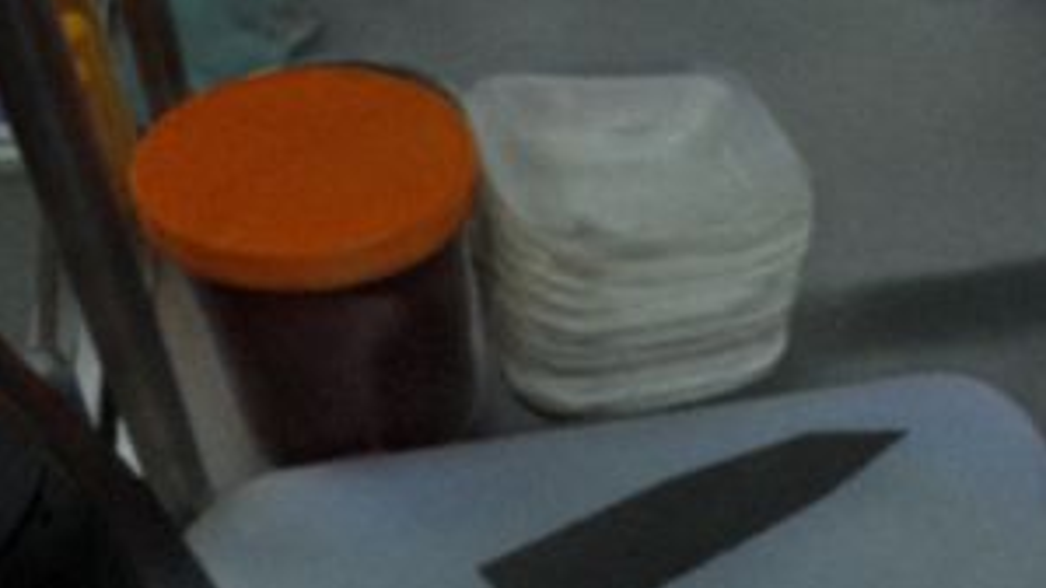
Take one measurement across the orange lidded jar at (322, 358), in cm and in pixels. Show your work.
True span ≈ 11.8 cm
Edge pixels: (220, 373), (478, 337)
Apparent span = √((478 - 220)² + (373 - 337)²) = 260 px
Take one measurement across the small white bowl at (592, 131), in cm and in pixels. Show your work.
True span ≈ 14.5 cm
Edge pixels: (486, 177), (793, 147)
Apparent span = √((793 - 486)² + (177 - 147)²) = 308 px
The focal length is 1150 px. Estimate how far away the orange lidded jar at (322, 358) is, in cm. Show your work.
Distance from the camera = focal length · true span / apparent span = 1150 · 11.8 / 260 = 52.2 cm
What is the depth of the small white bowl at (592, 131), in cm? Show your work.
Distance from the camera = focal length · true span / apparent span = 1150 · 14.5 / 308 = 54.1 cm
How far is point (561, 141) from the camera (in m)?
0.581
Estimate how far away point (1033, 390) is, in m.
0.615
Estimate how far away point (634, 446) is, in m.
0.543
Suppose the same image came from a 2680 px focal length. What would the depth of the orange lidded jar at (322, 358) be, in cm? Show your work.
Distance from the camera = focal length · true span / apparent span = 2680 · 11.8 / 260 = 121.6 cm
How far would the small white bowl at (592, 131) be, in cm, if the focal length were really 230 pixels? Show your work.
Distance from the camera = focal length · true span / apparent span = 230 · 14.5 / 308 = 10.8 cm
